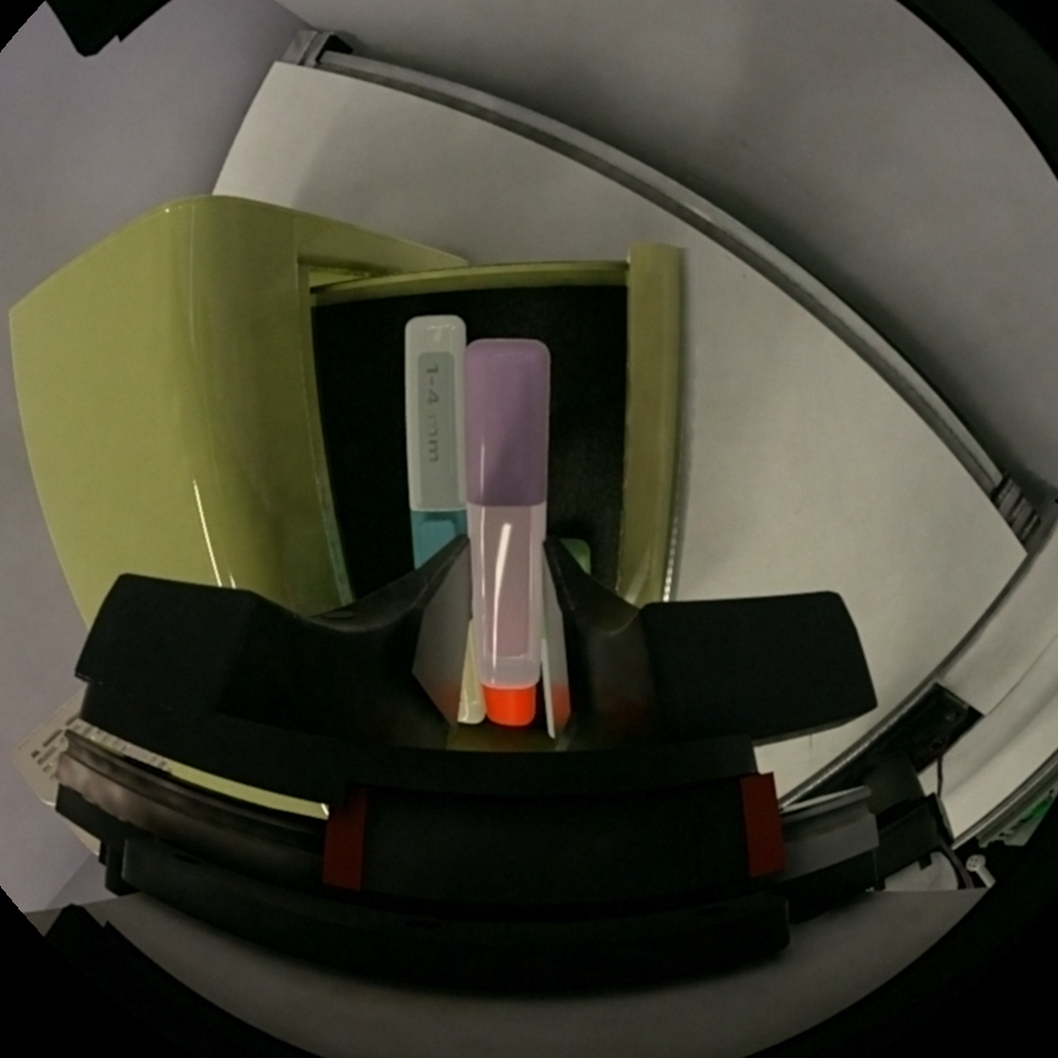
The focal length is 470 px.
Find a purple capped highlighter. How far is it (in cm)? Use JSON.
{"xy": [512, 657], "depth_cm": 14.8}
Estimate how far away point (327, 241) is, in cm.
12.2
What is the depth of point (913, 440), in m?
0.23
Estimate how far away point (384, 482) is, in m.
0.20
